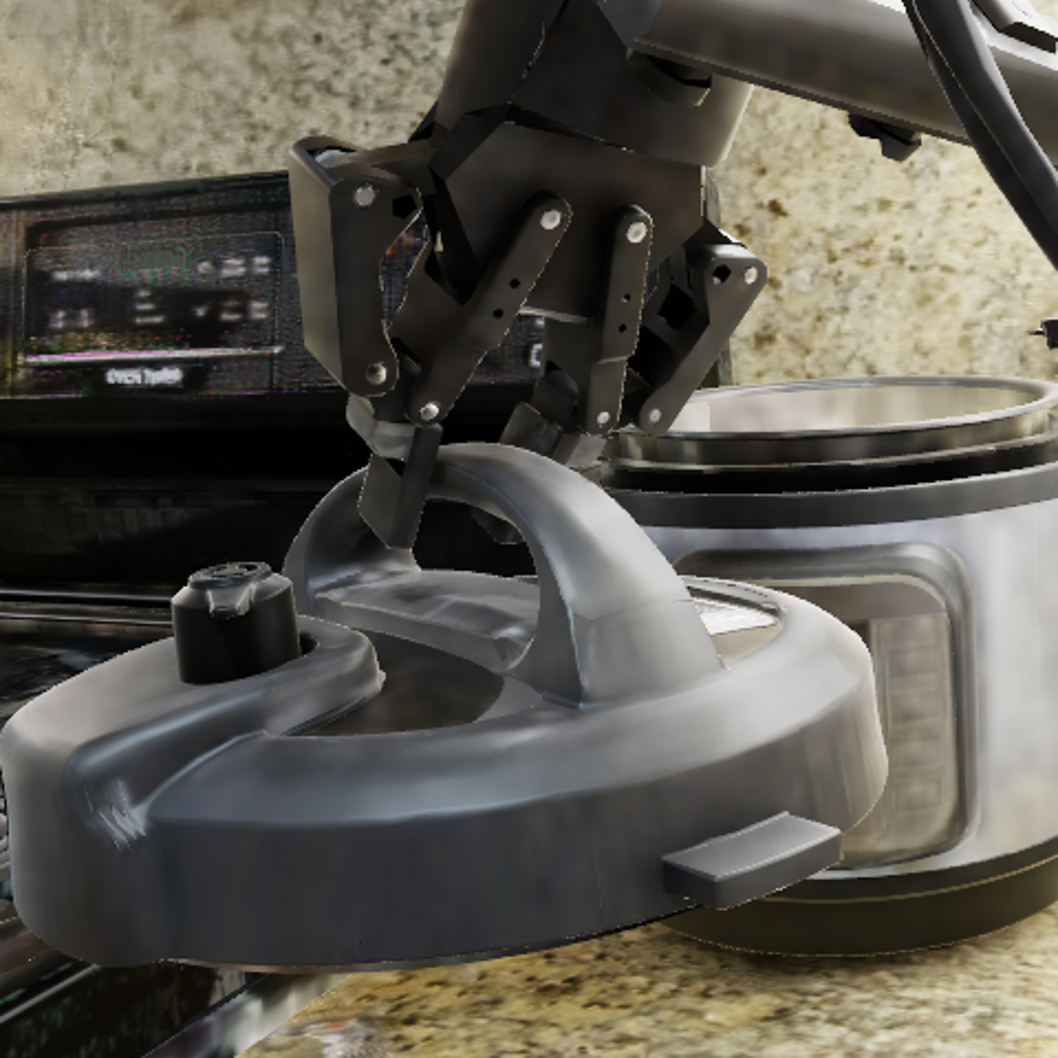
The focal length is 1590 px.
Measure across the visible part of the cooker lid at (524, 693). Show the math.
Physical span ≈ 21.2 cm
Endpoints: (2, 778), (859, 639)
Apparent span = √((859 − 2)² + (778 − 639)²) = 868 px
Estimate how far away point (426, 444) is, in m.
0.41
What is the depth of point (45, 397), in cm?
109.3
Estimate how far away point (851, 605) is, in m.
0.57
